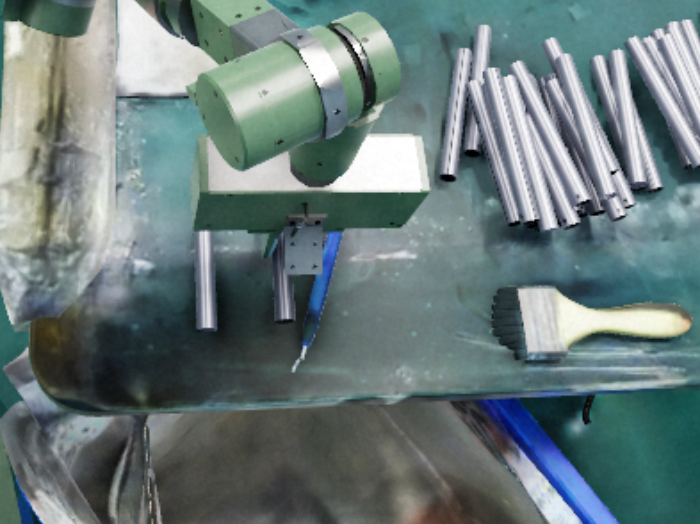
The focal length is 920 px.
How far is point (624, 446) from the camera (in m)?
1.58
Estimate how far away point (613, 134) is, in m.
0.88
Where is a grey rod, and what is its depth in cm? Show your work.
Location: (542, 189)
Opposite edges: (510, 75), (549, 231)
Span in pixels = sqrt((549 - 510)^2 + (231 - 75)^2) = 161 px
Real span: about 14.2 cm
Depth = focal length * real span / span in pixels = 920 * 14.2 / 161 = 81.1 cm
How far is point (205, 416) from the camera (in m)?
1.11
